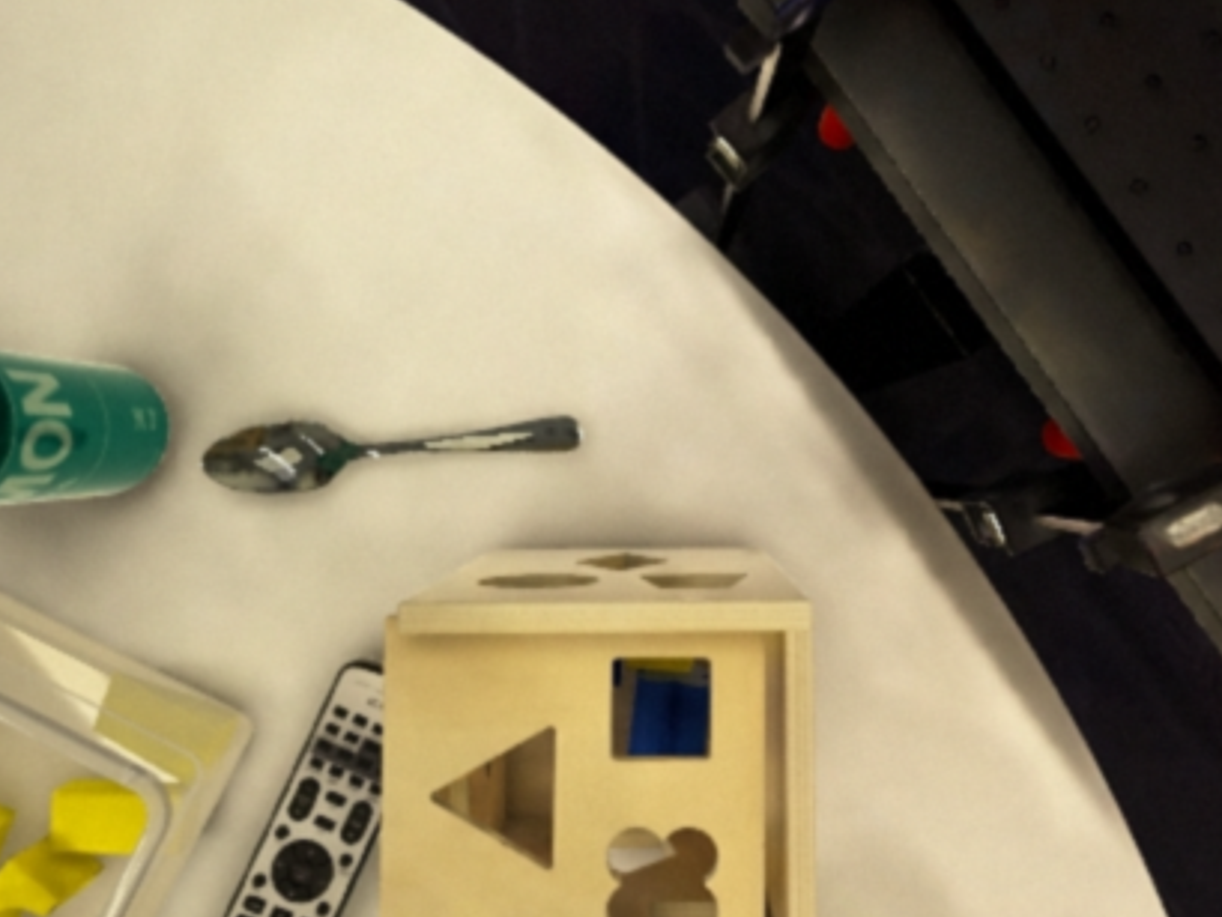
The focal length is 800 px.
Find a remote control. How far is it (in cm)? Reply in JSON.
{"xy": [342, 825], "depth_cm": 38.0}
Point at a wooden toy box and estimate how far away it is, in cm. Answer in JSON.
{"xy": [473, 864], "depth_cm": 27.5}
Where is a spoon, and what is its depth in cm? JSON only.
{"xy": [285, 461], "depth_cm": 40.2}
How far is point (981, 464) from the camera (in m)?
1.171
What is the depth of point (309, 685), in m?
0.404
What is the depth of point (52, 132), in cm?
41.0
